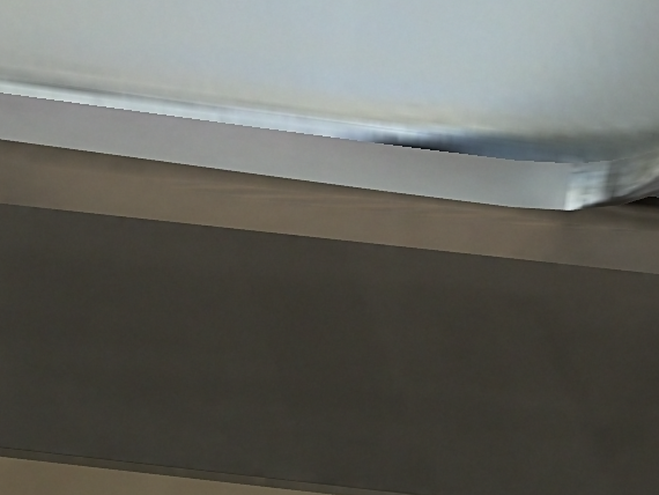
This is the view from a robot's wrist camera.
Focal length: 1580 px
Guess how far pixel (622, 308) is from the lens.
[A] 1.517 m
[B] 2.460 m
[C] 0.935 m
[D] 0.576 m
C
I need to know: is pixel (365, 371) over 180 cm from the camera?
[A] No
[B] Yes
A
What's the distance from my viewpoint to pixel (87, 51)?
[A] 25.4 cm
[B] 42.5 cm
A
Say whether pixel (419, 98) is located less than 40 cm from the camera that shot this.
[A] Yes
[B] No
A
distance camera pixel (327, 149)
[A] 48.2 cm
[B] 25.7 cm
B
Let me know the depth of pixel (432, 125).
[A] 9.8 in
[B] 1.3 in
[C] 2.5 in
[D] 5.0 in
A
